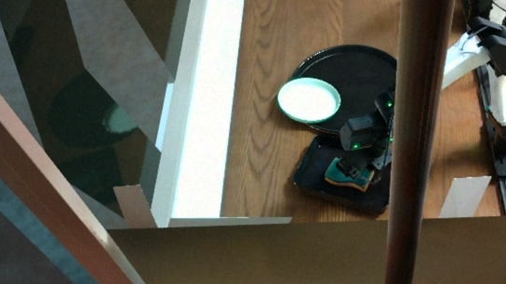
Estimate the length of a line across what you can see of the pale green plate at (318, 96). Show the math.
Physical span ≈ 18.7 cm
Edges: (278, 100), (340, 100)
Span in the image = 340 − 278 = 62 px
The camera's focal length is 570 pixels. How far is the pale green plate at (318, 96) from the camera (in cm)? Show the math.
Depth = focal length × physical span ÷ span in the image = 570 × 18.7 ÷ 62 = 171.9 cm
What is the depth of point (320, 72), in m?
1.79
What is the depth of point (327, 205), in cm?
152.3
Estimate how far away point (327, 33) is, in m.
1.88
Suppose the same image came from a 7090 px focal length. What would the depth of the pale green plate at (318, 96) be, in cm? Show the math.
Depth = focal length × physical span ÷ span in the image = 7090 × 18.7 ÷ 62 = 2138.4 cm
